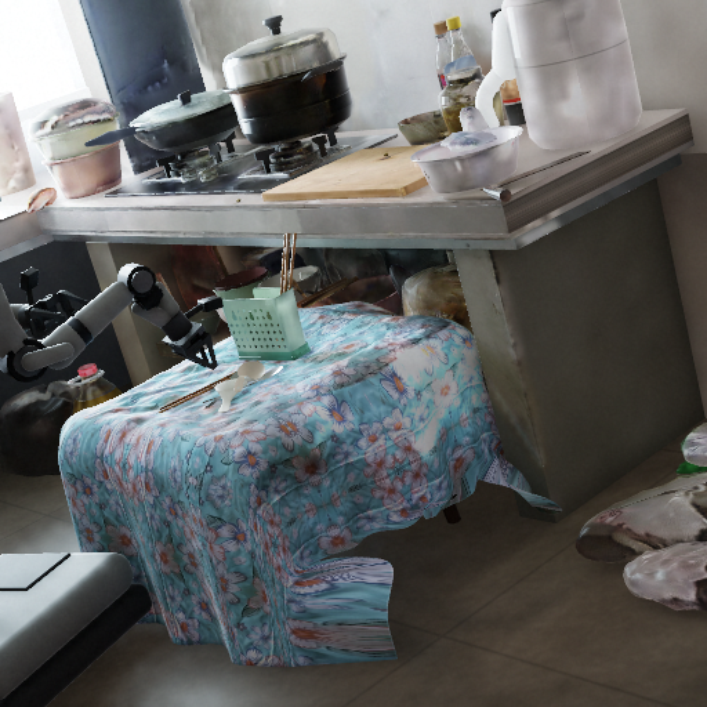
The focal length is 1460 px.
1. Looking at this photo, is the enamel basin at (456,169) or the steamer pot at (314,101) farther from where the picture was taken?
The steamer pot
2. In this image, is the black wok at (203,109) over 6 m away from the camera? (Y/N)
N
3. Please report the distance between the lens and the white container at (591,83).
2.92 m
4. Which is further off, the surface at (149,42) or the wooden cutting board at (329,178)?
The surface at (149,42)
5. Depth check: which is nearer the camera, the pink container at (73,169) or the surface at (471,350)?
The surface at (471,350)
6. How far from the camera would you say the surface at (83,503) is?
3.13 m
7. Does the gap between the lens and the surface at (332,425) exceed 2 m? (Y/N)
Y
